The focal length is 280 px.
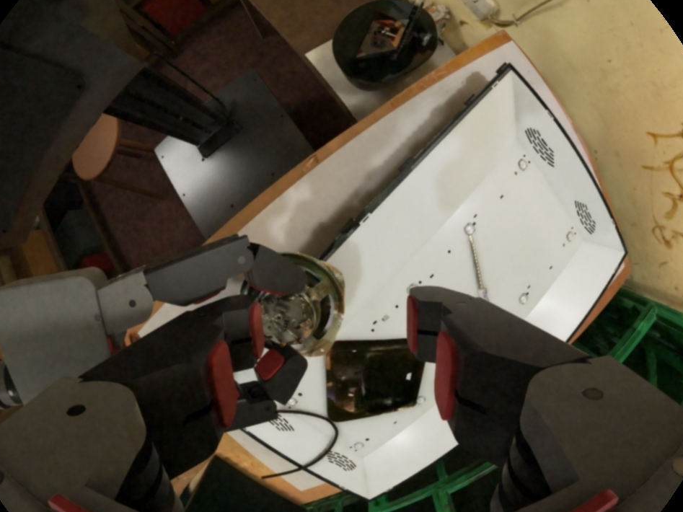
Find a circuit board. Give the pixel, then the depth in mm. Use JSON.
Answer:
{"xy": [379, 42], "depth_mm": 511}

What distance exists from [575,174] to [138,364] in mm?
554

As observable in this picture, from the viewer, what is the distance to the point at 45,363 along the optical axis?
0.120 metres

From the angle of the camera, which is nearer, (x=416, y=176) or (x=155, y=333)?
(x=155, y=333)

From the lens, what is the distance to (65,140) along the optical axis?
0.179m

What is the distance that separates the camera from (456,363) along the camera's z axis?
8.8cm

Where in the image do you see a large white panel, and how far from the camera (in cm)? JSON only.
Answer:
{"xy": [567, 291], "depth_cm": 38.3}

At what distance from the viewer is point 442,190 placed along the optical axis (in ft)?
1.167

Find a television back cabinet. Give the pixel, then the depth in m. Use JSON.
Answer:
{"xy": [335, 244], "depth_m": 0.343}

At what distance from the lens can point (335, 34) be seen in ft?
1.785

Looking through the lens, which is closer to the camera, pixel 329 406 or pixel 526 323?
pixel 526 323

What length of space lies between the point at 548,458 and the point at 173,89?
797 mm

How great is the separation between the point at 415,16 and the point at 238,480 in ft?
3.921

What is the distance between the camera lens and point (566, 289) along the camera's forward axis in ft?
1.261

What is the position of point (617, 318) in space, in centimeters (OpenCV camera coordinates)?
(84.8, 18.3, 56.0)

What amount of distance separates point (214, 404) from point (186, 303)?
0.429 ft

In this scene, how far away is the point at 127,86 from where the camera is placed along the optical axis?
0.430 m

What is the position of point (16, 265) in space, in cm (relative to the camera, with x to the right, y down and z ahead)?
(-166.3, 3.4, 75.1)

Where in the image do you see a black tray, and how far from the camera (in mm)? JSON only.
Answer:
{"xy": [367, 379], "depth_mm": 410}

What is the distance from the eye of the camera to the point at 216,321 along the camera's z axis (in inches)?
4.95
